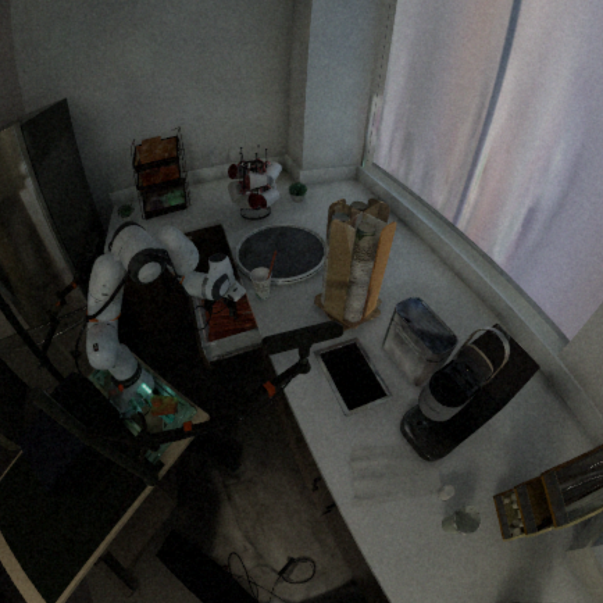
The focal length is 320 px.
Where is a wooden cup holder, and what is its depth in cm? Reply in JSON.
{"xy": [384, 245], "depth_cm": 102.1}
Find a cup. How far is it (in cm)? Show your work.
Pixel: (364, 236)
Edges: (362, 263), (368, 222)
Size in the image = sqrt((368 - 362)**2 + (263 - 222)**2) = 41 px
Actual size ~ 13.6 cm
Depth = focal length * actual size / size in the image = 320 * 13.6 / 41 = 106.1 cm
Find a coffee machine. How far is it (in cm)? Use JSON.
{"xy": [493, 360], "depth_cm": 81.8}
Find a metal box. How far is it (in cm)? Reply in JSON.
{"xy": [424, 329], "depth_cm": 101.5}
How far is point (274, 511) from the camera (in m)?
1.48
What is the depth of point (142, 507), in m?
1.22
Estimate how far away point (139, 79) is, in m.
1.34
